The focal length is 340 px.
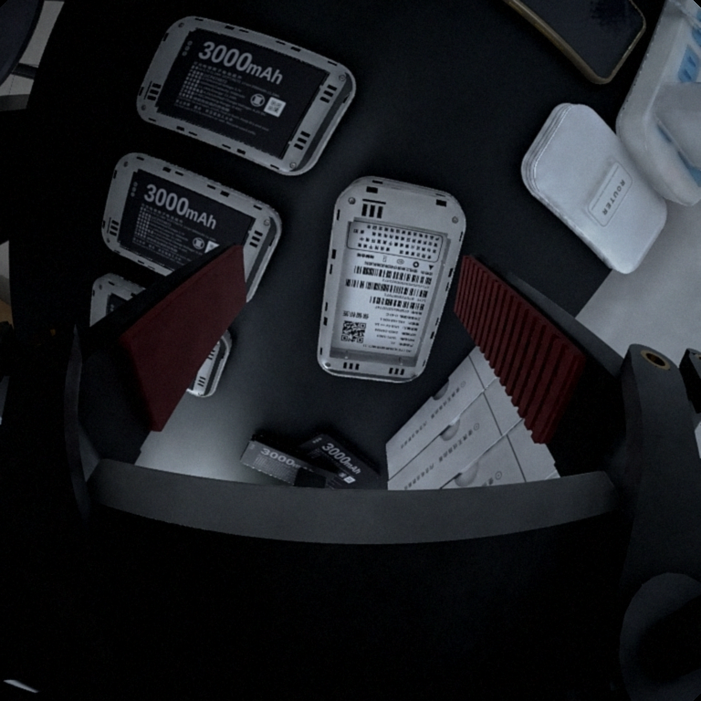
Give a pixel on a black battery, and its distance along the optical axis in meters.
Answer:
(279, 94), 0.123 meters

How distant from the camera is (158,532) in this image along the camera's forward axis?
20mm

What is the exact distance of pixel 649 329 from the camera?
0.547 ft

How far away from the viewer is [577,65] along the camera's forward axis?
108 millimetres

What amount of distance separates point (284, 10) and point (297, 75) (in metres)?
0.05

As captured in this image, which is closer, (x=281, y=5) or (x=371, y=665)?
(x=371, y=665)

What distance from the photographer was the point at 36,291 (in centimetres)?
19.0

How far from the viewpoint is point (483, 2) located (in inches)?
3.88

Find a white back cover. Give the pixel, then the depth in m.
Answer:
[616,190], 0.137 m

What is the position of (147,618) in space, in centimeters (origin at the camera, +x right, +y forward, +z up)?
(-1.3, 1.4, -1.7)

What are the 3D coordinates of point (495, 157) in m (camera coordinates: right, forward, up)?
(0.078, 0.150, 0.104)

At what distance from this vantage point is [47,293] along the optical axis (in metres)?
0.19

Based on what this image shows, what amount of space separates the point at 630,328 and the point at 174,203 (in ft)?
0.99

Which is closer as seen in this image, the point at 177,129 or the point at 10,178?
the point at 177,129

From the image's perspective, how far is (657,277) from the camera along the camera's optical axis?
0.552 ft

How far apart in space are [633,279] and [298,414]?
11.14 inches

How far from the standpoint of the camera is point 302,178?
0.16 meters

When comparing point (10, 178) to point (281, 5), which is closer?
point (281, 5)

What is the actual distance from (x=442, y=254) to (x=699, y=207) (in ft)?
0.72
